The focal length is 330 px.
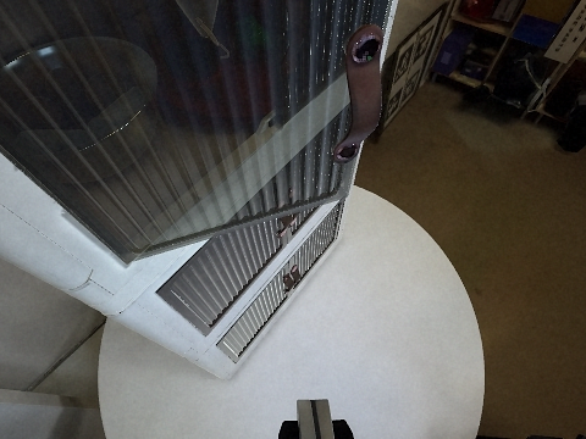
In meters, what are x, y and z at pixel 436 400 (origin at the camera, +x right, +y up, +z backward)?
(0.311, -0.393, -0.712)

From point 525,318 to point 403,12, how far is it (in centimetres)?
150.1

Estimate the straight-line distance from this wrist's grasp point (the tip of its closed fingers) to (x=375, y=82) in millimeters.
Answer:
165

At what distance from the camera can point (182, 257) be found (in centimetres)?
31.6

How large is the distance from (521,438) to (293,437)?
1655 millimetres

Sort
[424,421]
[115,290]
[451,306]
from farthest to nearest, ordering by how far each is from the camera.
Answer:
1. [451,306]
2. [424,421]
3. [115,290]

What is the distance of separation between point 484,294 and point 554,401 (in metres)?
0.472

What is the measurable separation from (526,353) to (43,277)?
5.854ft

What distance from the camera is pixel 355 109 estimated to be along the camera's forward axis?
18.6cm

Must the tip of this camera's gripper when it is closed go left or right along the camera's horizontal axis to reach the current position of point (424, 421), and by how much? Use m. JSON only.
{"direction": "right", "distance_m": 0.269}

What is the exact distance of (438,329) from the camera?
2.589ft

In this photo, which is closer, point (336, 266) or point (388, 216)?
point (336, 266)

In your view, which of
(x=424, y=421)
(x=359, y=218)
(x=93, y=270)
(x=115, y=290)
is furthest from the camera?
(x=359, y=218)

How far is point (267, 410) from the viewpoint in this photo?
706mm

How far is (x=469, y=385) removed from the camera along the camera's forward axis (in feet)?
2.380

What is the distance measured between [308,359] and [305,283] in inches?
7.17

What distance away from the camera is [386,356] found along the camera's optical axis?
75.9 cm

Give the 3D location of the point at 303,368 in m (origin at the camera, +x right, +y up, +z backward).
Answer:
(0.024, -0.342, -0.748)

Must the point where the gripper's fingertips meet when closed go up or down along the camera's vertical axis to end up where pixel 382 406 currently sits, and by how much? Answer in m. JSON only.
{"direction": "down", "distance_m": 0.332}

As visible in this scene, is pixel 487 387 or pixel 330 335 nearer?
pixel 330 335

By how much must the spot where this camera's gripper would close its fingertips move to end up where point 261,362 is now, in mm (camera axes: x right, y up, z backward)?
(-79, -260, -635)

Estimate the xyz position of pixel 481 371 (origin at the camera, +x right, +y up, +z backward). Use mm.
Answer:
(425, -342, -741)

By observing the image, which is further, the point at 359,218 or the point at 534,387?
the point at 534,387

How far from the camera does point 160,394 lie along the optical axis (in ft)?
2.377

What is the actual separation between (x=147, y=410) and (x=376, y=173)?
1.660 m

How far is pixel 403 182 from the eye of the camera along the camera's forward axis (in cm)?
193.7

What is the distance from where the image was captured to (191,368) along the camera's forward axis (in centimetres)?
75.1
